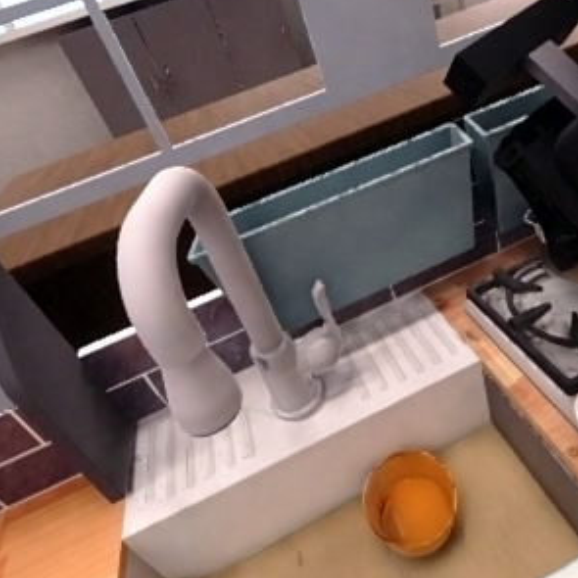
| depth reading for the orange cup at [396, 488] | 0.424 m |
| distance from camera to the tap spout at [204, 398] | 0.233 m |
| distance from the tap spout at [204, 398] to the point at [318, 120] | 0.446 m |
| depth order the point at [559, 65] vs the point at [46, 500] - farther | the point at [46, 500] |
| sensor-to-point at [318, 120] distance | 0.568 m |
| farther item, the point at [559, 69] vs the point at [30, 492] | the point at [30, 492] |
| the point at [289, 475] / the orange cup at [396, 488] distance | 0.106 m |
